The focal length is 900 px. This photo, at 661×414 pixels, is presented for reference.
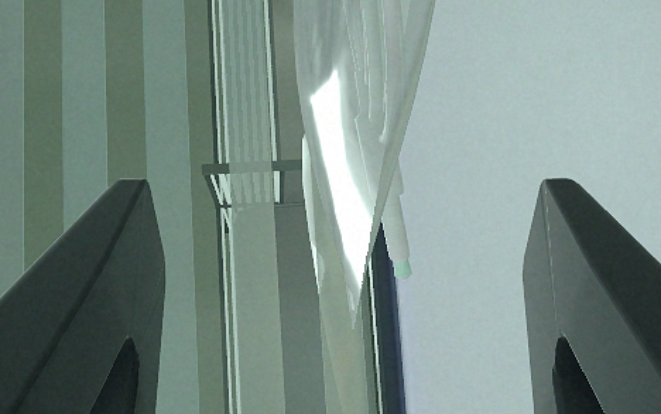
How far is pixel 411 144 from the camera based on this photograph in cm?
33.0

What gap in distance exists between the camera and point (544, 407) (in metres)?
0.085

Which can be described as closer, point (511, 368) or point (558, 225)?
point (558, 225)

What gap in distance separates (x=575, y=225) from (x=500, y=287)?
0.827ft

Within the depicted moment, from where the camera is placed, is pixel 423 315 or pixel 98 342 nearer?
pixel 98 342

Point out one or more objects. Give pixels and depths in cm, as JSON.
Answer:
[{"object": "filled clear bag", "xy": [339, 54], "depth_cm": 10.5}]

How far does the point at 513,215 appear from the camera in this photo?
32.8 cm

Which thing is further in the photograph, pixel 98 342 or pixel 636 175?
pixel 636 175

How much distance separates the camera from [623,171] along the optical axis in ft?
1.093

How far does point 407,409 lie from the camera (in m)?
0.310

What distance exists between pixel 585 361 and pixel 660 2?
1.013 feet

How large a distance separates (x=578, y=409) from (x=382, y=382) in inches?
9.27

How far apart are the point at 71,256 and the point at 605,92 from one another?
299 millimetres

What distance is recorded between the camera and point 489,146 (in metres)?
0.332

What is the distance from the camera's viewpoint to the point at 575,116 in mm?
336

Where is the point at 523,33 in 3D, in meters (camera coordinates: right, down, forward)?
(0.074, -0.066, 0.341)

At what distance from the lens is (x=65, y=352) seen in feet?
0.203

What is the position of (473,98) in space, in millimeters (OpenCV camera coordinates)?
(54, -41, 335)
